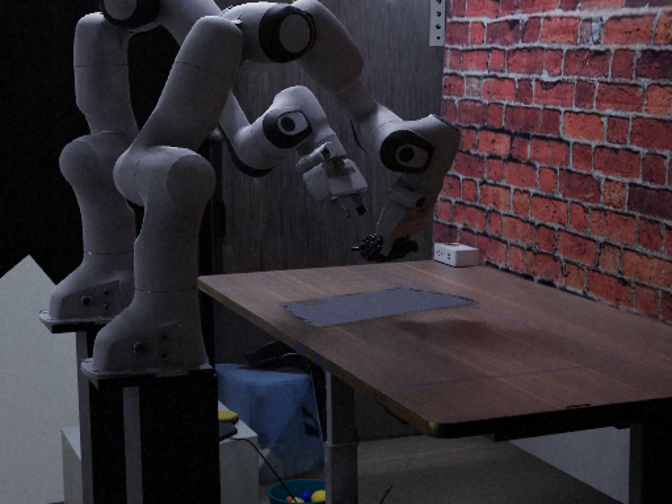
- Which object lies further away from the lens, the white power strip box seen at (454, 253) or the plastic wrap seen at (344, 307)?
- The white power strip box.
- Is it more than 2 meters from the camera to the toy grapes seen at (402, 247)?
- Yes.
- Estimate the camera's range to pixel (478, 484). Measure in meters.
- About 4.36 meters.
- Is it more than 3 meters from the camera to pixel (183, 420)?
- No.
